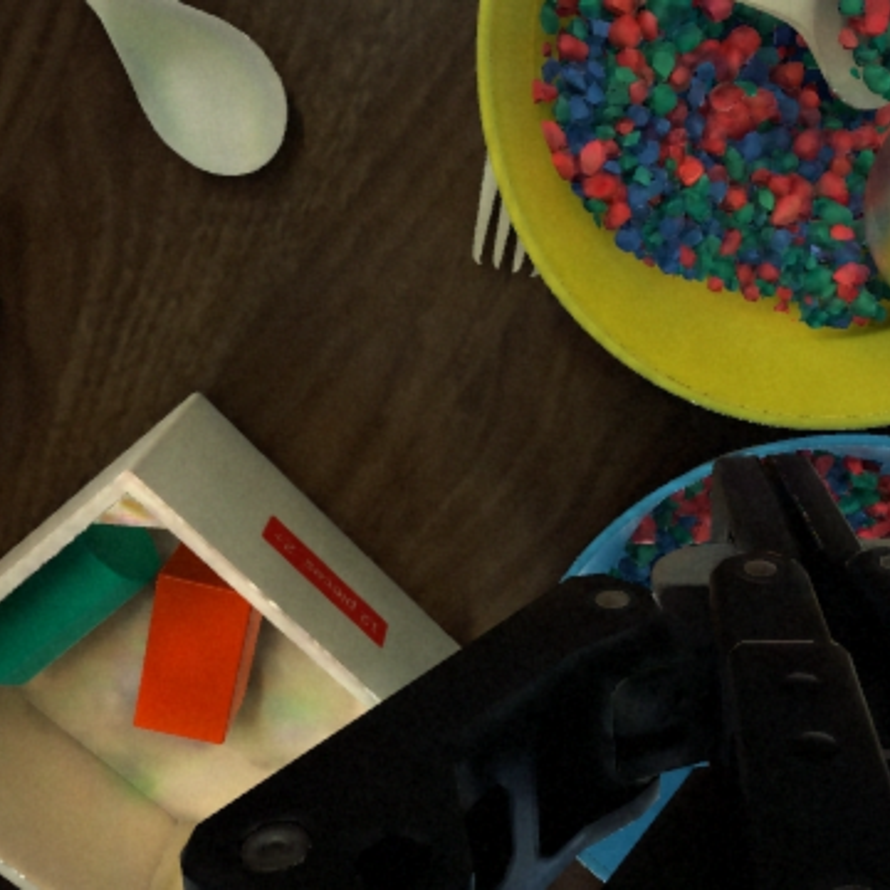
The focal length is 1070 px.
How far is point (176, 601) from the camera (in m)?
0.33
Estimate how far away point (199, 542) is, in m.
0.28
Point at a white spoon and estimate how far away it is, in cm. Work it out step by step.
Position in the image: (243, 127)
Endpoints: (141, 101), (254, 42)
Size in the image = √((254 - 141)² + (101 - 42)²) = 127 px
Actual size ≈ 3.6 cm
Distance = focal length × actual size / size in the image = 1070 × 3.6 / 127 = 30.3 cm
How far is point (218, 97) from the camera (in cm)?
29.8
